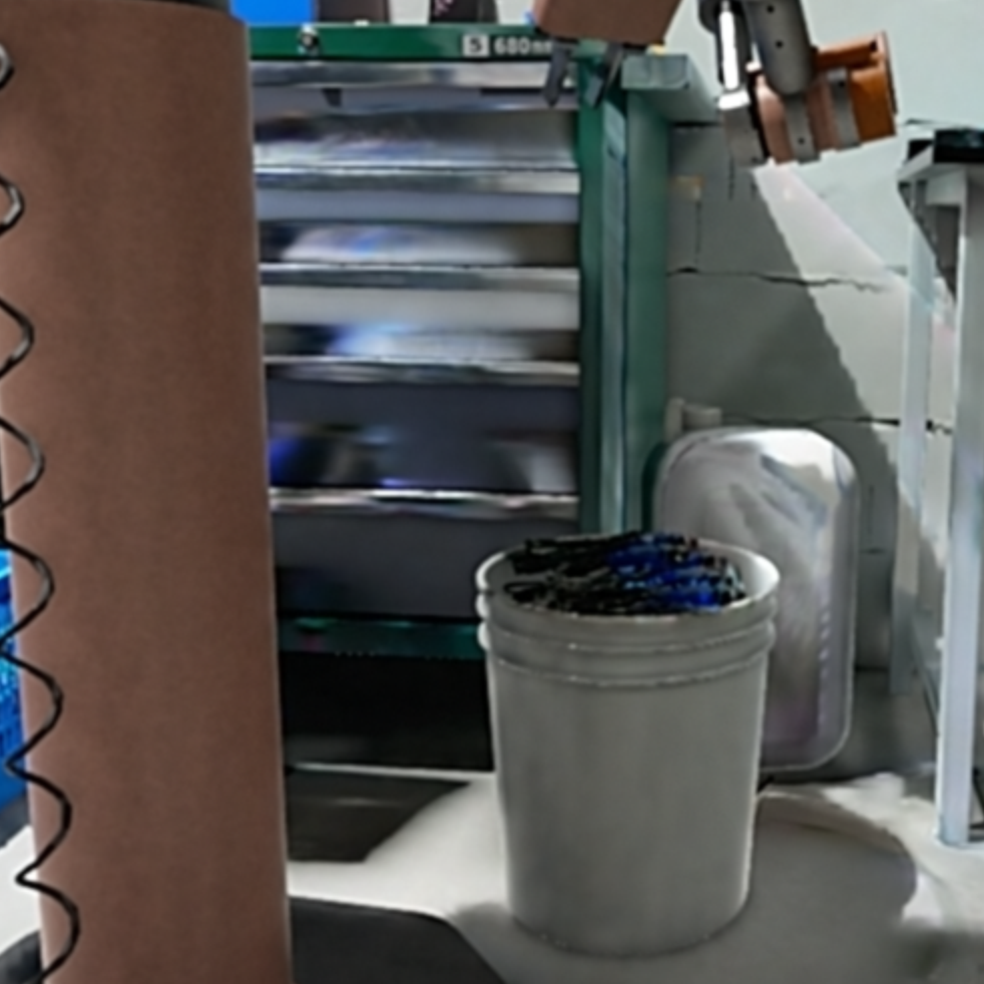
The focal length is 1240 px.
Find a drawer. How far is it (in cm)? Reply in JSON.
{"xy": [483, 221], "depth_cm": 139.1}
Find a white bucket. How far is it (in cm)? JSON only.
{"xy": [590, 750], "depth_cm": 111.1}
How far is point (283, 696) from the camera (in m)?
1.77
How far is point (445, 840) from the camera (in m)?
1.37
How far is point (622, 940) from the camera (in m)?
1.15
